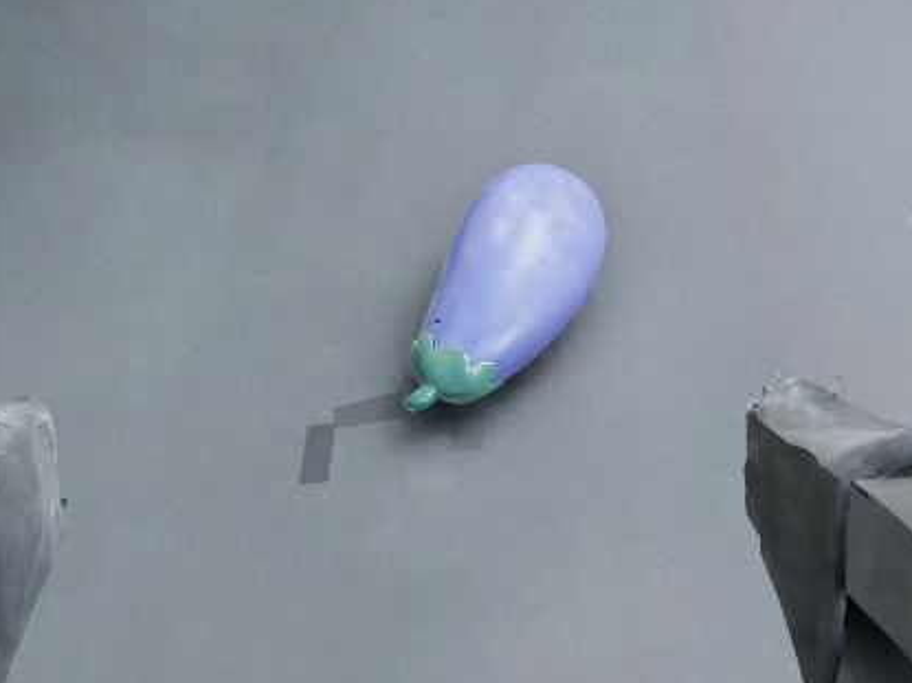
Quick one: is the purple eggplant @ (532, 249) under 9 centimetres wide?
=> Yes
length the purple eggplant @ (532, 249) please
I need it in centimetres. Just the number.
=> 6.8
